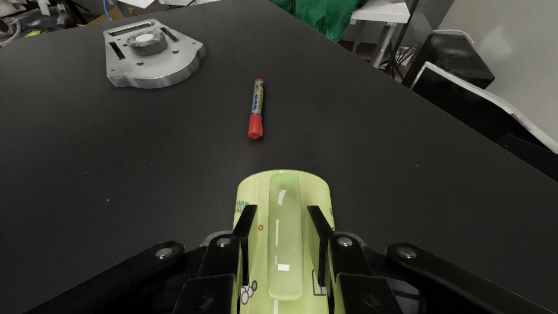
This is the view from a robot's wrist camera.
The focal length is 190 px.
Relative to the end effector, the silver metal plate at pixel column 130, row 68 falls on the left.
To center on the marker at pixel column 258, row 92, the arm must translate left.
Relative to the gripper's fingertips, the surface at column 415, row 165 is positioned 17.7 cm to the right, 1.0 cm up and 13.9 cm forward.
The displacement from the fingertips to the surface at column 243, row 194 in the end-effector frame is 3.0 cm to the left, 0.4 cm up and 3.9 cm forward.
The fingertips would draw even with the marker at pixel column 258, row 92 after a forward move of 21.6 cm.
Expressed in the hand's own frame, the displacement to the surface at column 392, row 150 is 15.5 cm to the right, 2.8 cm up and 15.5 cm forward.
The approach-axis offset between the TCP and the silver metal plate is 26.6 cm.
